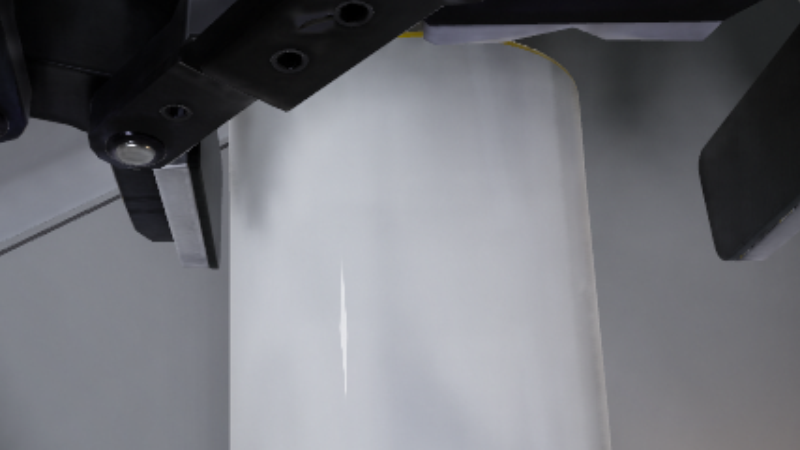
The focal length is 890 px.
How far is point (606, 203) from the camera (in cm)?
28.3
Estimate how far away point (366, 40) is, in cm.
8.4
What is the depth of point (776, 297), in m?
0.299
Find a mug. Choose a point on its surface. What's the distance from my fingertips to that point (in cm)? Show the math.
Where the fingertips would meet: pixel (449, 246), depth: about 16.8 cm
Mug: pixel (413, 261), depth: about 16.4 cm
Ahead = object depth - fingertip depth = 16.4 - 16.8 = -0.4 cm
Right of the fingertips: about -0.7 cm
Down from the fingertips: about 0.3 cm
Distance = sqrt(ahead^2 + right^2 + down^2) = sqrt((-0.4)^2 + (-0.7)^2 + 0.3^2) = 0.9 cm
